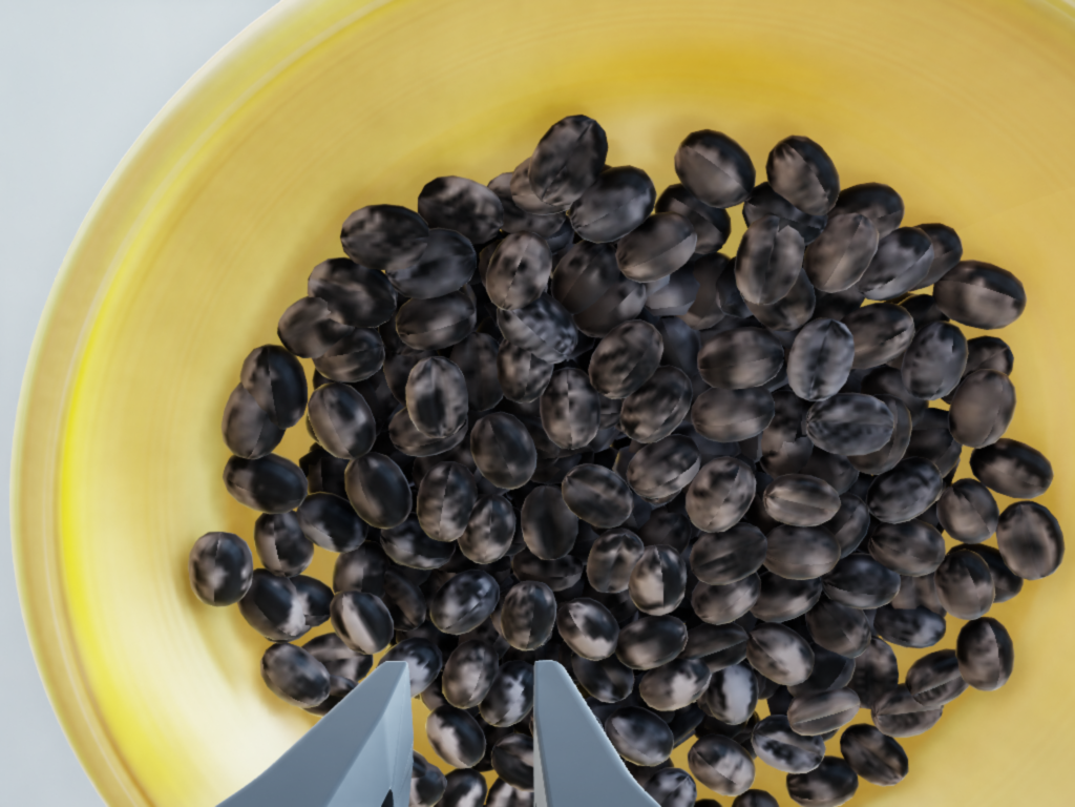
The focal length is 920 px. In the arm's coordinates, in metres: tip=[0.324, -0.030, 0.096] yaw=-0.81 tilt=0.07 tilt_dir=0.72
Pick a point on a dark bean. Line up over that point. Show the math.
Dark bean: at (467, 596)
Spot straight below the gripper: (481, 615)
Offset right in the image ≈ -0.002 m
Offset up in the image ≈ 0.003 m
Image right, in the arm's axes = (cos(yaw), sin(yaw)) = (cos(-0.81), sin(-0.81)) = (0.689, -0.724)
Image up, in the arm's axes = (-sin(yaw), cos(yaw)) = (0.724, 0.689)
Move = offset right × image right + offset up × image up = -0.002 × (0.689, -0.724) + 0.003 × (0.724, 0.689) = (0.001, 0.004) m
New position = tip + move = (0.324, -0.030) + (0.001, 0.004) = (0.325, -0.026) m
Length of the move = √(0.001² + 0.004²) = 0.004 m
Lined up before the move (within 0.02 m)? 0.004 < 0.02, so yes
